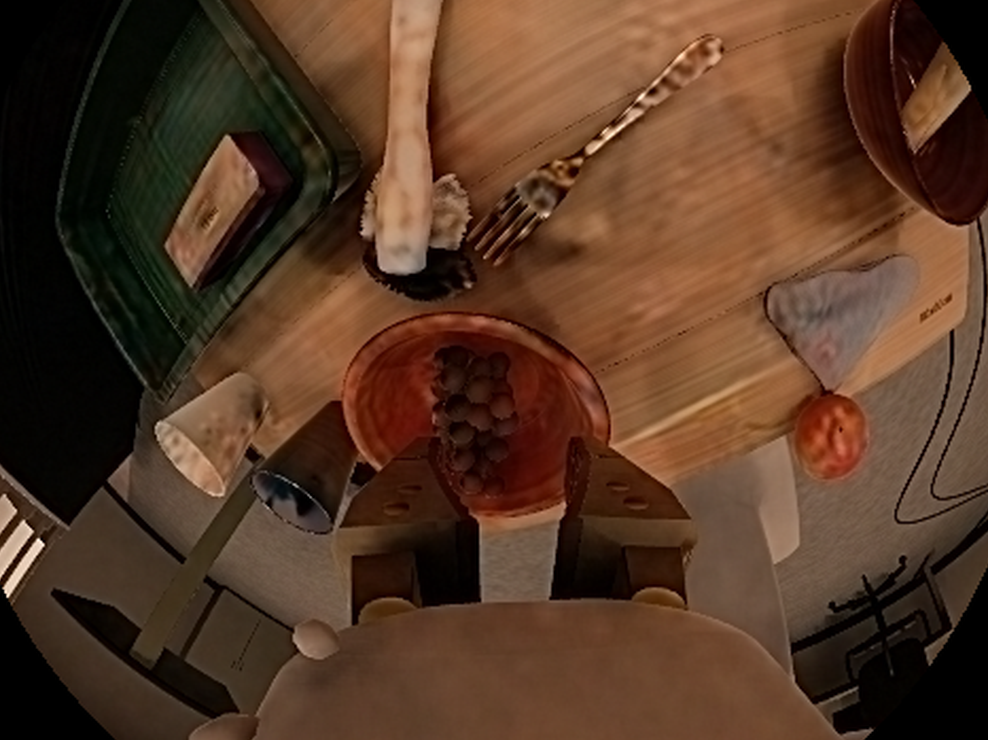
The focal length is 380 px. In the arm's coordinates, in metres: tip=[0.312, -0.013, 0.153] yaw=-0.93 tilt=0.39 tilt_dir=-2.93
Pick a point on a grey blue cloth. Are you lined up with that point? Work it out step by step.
Grey blue cloth: at (857, 306)
Spot straight below the gripper: (525, 351)
Error right in the picture ≈ 0.249 m
Error up in the picture ≈ 0.063 m
Picture right, in the arm's axes = (cos(yaw), sin(yaw)) = (cos(-0.93), sin(-0.93)) = (0.598, -0.802)
Picture up, in the arm's axes = (-sin(yaw), cos(yaw)) = (0.802, 0.598)
Move = error right × picture right + error up × picture up = 0.249 × (0.598, -0.802) + 0.063 × (0.802, 0.598) = (0.199, -0.162) m
Goal = tip + move = (0.312, -0.013) + (0.199, -0.162) = (0.511, -0.175) m
Length of the move = √(0.199² + (-0.162)²) = 0.257 m
Lined up (within 0.02 m)? 0.257 ≥ 0.02, so no
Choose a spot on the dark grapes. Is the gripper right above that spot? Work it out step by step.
Dark grapes: at (454, 412)
Spot straight below the gripper: (525, 351)
Error right in the picture ≈ -0.034 m
Error up in the picture ≈ -0.007 m
Picture right, in the arm's axes = (cos(yaw), sin(yaw)) = (cos(-0.93), sin(-0.93)) = (0.598, -0.802)
Picture up, in the arm's axes = (-sin(yaw), cos(yaw)) = (0.802, 0.598)
Move = error right × picture right + error up × picture up = -0.034 × (0.598, -0.802) + (-0.007) × (0.802, 0.598) = (-0.026, 0.023) m
Goal = tip + move = (0.312, -0.013) + (-0.026, 0.023) = (0.286, 0.010) m
Length of the move = √((-0.026)² + 0.023²) = 0.035 m
Lined up (within 0.02 m)? 0.035 ≥ 0.02, so no
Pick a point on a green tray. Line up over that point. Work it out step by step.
Green tray: at (213, 56)
Spot straight below the gripper: (525, 351)
Error right in the picture ≈ -0.238 m
Error up in the picture ≈ 0.235 m
Picture right, in the arm's axes = (cos(yaw), sin(yaw)) = (cos(-0.93), sin(-0.93)) = (0.598, -0.802)
Picture up, in the arm's axes = (-sin(yaw), cos(yaw)) = (0.802, 0.598)
Move = error right × picture right + error up × picture up = -0.238 × (0.598, -0.802) + 0.235 × (0.802, 0.598) = (0.046, 0.331) m
Goal = tip + move = (0.312, -0.013) + (0.046, 0.331) = (0.358, 0.318) m
Length of the move = √(0.046² + 0.331²) = 0.334 m
Lined up already (within 0.02 m)? 0.334 ≥ 0.02, so no
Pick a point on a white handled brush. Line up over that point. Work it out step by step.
White handled brush: at (410, 240)
Spot straight below the gripper: (525, 351)
Error right in the picture ≈ -0.061 m
Error up in the picture ≈ 0.082 m
Picture right, in the arm's axes = (cos(yaw), sin(yaw)) = (cos(-0.93), sin(-0.93)) = (0.598, -0.802)
Picture up, in the arm's axes = (-sin(yaw), cos(yaw)) = (0.802, 0.598)
Move = error right × picture right + error up × picture up = -0.061 × (0.598, -0.802) + 0.082 × (0.802, 0.598) = (0.029, 0.098) m
Goal = tip + move = (0.312, -0.013) + (0.029, 0.098) = (0.341, 0.085) m
Length of the move = √(0.029² + 0.098²) = 0.102 m
Lined up already (within 0.02 m)? 0.102 ≥ 0.02, so no
